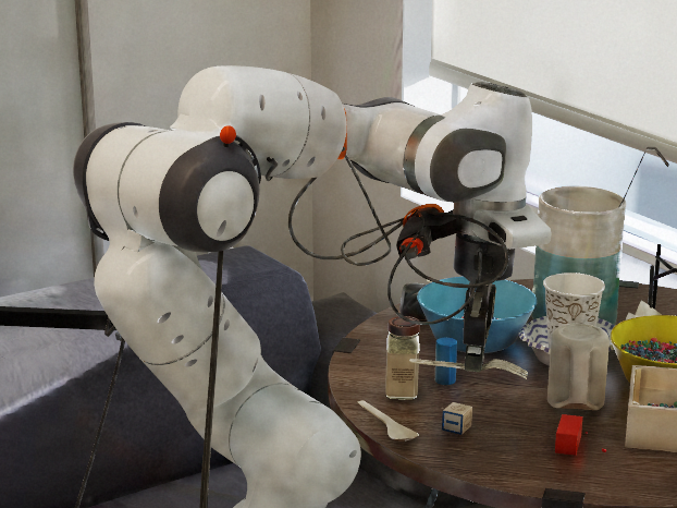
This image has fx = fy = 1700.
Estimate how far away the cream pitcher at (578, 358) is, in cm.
244.0
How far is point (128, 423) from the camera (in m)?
3.35
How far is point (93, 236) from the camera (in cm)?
365.0
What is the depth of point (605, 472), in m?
2.16
